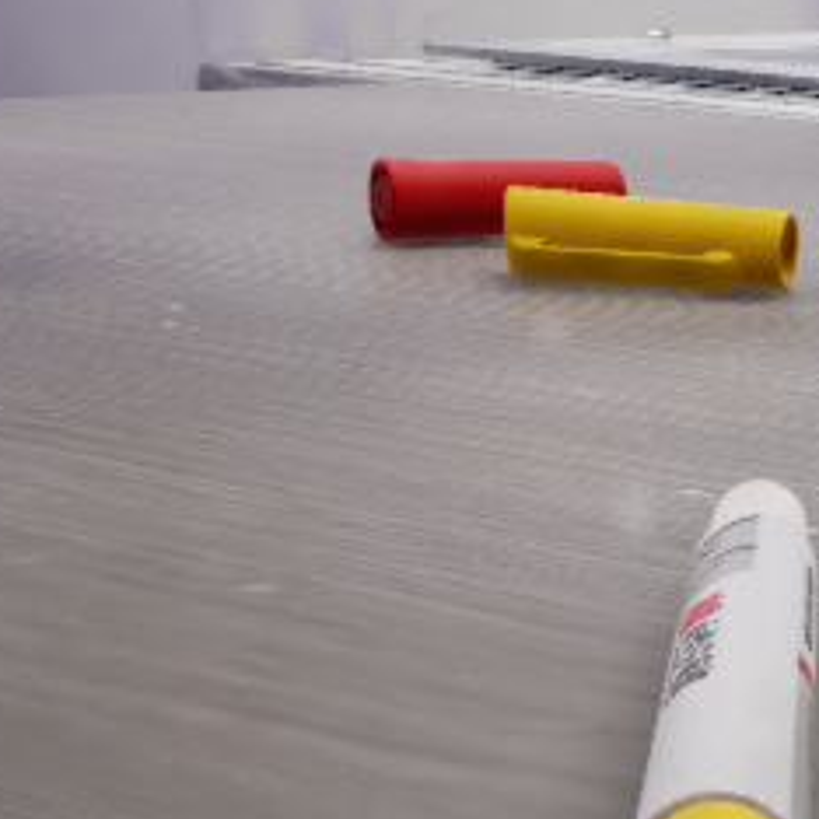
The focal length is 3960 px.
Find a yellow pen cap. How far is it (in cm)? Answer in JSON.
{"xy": [750, 257], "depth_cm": 53.7}
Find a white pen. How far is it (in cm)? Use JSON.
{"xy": [757, 624], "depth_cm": 26.8}
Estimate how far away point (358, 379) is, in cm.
44.8
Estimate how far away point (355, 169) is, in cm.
70.5
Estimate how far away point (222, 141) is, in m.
0.753
